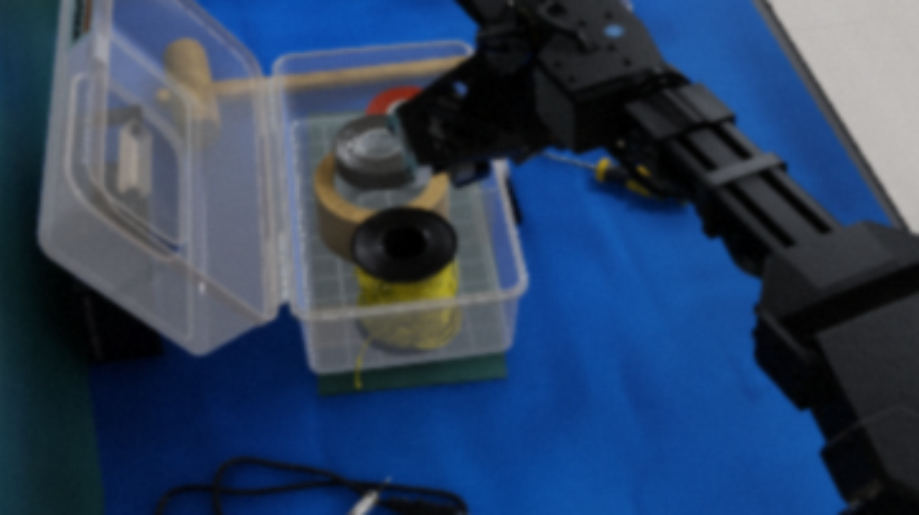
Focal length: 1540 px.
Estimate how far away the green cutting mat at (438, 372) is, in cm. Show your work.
Physical size: about 14.3 cm
Endpoints: (317, 387), (504, 364)
Size in pixels = sqrt((504 - 317)^2 + (387 - 364)^2) = 188 px
Distance from the camera = focal length * physical size / size in pixels = 1540 * 14.3 / 188 = 117.1 cm
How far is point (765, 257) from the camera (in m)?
0.70
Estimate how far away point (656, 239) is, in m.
1.32
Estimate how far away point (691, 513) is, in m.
1.10
